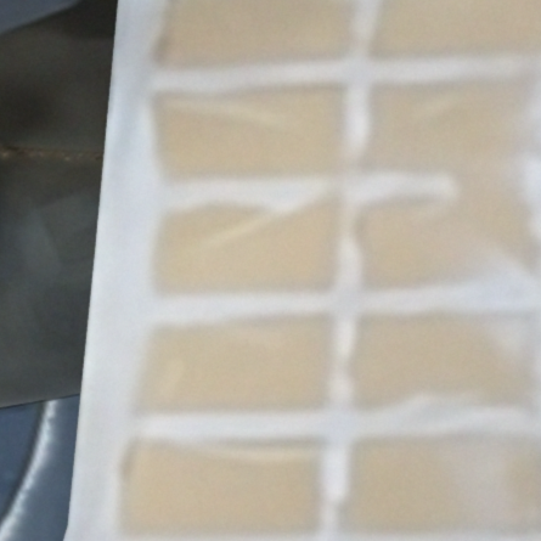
I'd like the distance from the camera to the spot at pixel (139,420).
A) 0.12 m
B) 0.20 m
Answer: A
Which of the two, the spot at pixel (51,506) or the spot at pixel (46,52), is further from the camera?
A) the spot at pixel (51,506)
B) the spot at pixel (46,52)
Answer: B
What's the camera's distance to the spot at pixel (447,458)?
A) 0.35 m
B) 0.20 m
C) 0.11 m
Answer: C
Straight-line distance, the spot at pixel (447,458) to the spot at pixel (139,420)?
Answer: 0.04 m
How far does the spot at pixel (32,443) lie from the point of view of this shot?
A) 0.19 m
B) 0.37 m
Answer: A
